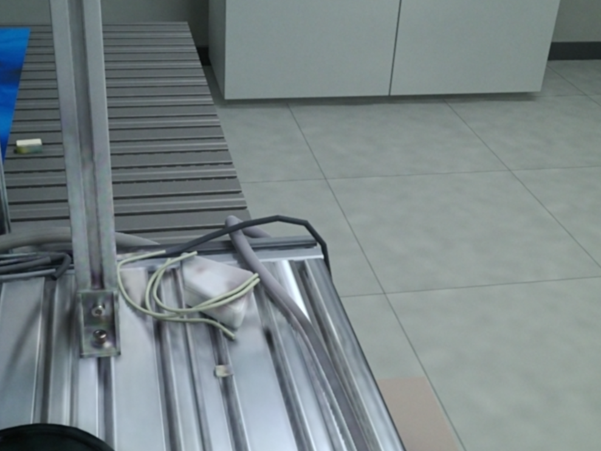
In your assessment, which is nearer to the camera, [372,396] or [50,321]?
[372,396]

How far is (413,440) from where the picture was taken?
94.2cm

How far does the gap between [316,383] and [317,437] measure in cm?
5.2

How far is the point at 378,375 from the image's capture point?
1722 millimetres

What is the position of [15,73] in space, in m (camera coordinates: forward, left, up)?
(1.309, 0.450, 0.241)

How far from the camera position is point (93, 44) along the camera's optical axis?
50.3 cm

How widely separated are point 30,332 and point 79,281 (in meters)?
0.06

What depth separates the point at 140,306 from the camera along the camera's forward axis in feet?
2.08

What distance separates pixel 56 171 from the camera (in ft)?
3.43

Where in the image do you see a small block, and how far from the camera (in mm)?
(31,147), 1068 mm

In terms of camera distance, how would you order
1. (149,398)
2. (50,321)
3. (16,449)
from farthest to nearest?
(50,321) → (149,398) → (16,449)

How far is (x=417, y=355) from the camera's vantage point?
178.6 cm

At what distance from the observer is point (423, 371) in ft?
5.71

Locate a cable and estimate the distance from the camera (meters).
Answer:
(132, 259), 0.683 meters

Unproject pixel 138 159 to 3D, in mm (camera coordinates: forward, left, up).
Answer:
(1073, 210, 85)

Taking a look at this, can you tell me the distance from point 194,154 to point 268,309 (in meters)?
0.49

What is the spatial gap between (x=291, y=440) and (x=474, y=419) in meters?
1.19

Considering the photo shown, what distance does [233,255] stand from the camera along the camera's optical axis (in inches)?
27.67

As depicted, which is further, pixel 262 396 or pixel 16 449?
pixel 262 396
